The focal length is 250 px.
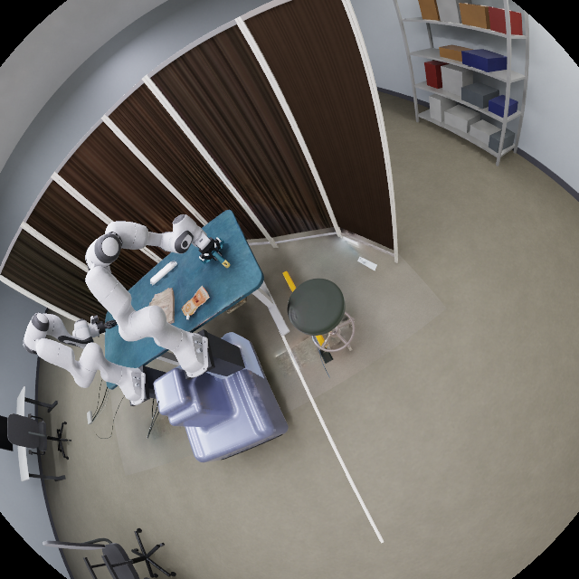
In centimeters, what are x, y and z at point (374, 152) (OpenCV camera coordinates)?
(39.9, -64.6, 102.0)

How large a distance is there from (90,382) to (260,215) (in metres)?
1.627

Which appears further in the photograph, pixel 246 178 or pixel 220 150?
pixel 246 178

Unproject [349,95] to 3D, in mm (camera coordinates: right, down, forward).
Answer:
(249, -803, 804)

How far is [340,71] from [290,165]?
77.7 centimetres

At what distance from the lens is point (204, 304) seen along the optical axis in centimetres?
128.3

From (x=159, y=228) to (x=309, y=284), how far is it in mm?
1448

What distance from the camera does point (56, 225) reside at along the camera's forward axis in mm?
1319

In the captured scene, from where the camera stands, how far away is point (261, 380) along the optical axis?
1.503m

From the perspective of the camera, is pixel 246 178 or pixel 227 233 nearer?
pixel 227 233

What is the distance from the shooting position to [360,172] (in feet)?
3.982

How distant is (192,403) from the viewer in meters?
1.090

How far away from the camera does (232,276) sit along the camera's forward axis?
4.244ft

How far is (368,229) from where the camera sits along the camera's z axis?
1660 millimetres

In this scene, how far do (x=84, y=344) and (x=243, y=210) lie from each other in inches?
57.88

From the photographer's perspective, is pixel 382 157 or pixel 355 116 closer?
pixel 355 116

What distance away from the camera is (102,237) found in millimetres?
685
